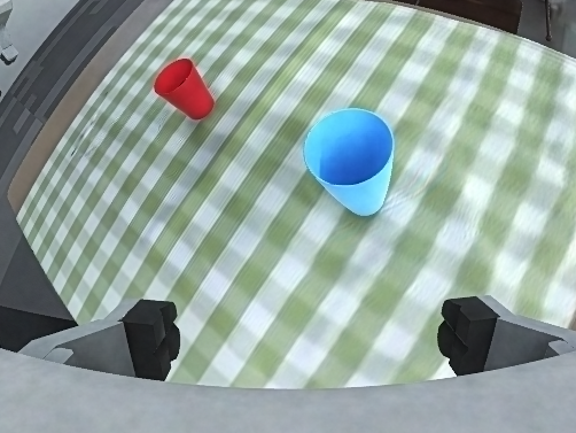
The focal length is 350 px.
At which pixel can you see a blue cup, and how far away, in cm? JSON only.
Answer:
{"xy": [342, 167], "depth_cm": 35.0}

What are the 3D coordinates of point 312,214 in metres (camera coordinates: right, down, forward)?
(0.028, -0.003, 0.387)

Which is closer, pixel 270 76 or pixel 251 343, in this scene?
pixel 251 343

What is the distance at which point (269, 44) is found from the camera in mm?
516

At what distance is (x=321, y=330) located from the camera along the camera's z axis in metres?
0.338

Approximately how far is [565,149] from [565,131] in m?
0.027

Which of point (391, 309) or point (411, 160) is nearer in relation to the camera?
point (391, 309)

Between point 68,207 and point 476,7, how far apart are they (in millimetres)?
1147

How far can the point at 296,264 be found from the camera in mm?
372

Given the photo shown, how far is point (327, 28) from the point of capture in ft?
1.598

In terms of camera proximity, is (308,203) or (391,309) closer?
(391,309)

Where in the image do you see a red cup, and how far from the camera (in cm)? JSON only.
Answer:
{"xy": [191, 102], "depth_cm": 45.8}

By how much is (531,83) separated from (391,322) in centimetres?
35.1

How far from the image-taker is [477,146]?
347mm

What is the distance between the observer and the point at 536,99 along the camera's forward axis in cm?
33.8

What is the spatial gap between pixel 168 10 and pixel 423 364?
85.9 cm

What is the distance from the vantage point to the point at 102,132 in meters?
0.592

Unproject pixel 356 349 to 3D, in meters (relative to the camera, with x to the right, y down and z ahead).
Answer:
(0.067, 0.132, 0.320)

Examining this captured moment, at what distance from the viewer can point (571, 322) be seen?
25.0cm
